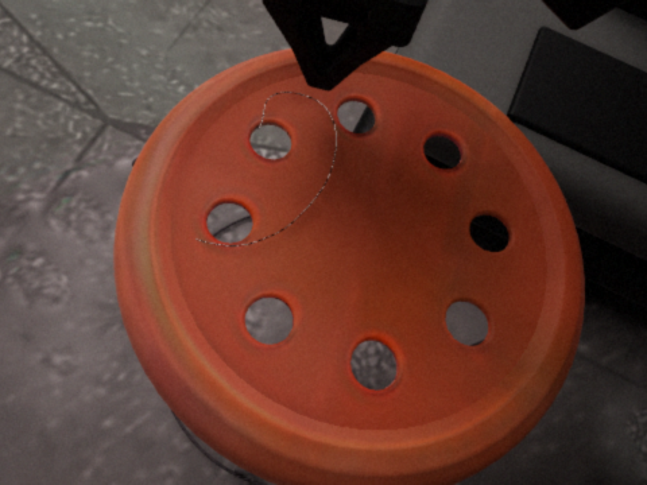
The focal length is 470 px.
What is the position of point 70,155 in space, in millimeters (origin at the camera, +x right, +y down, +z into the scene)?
(-343, -118, 612)

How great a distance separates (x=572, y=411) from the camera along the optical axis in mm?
597

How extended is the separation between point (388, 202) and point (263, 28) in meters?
0.58

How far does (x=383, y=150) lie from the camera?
0.989ft

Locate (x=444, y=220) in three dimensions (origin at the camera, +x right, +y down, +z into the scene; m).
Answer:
(0.074, -0.014, 0.291)

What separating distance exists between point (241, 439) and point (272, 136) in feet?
1.70

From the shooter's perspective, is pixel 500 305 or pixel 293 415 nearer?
pixel 293 415

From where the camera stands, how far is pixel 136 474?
19.27 inches

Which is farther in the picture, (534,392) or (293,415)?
(534,392)

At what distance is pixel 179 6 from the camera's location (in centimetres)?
73.8

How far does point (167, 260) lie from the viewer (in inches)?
9.63

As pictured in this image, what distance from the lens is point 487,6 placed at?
0.57m

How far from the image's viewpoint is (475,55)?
0.53m

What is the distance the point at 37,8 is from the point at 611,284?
0.90 metres

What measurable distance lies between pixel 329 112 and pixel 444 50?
0.30 m

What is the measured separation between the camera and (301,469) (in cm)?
22.3

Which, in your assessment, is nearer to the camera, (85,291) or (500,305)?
(500,305)
